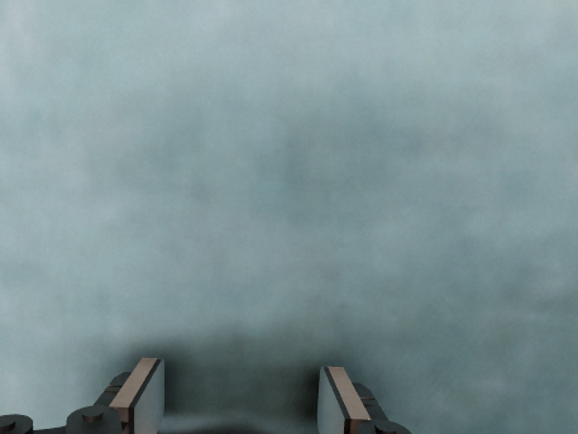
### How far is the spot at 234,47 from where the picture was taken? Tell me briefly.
Approximately 13.8 centimetres.

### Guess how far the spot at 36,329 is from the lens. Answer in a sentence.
It's roughly 13.9 centimetres from the lens.

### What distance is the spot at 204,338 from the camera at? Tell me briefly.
Around 14.4 centimetres.

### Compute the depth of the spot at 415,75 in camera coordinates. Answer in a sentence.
It's 14.3 centimetres away.

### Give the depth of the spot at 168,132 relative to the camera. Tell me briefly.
13.9 centimetres, roughly.

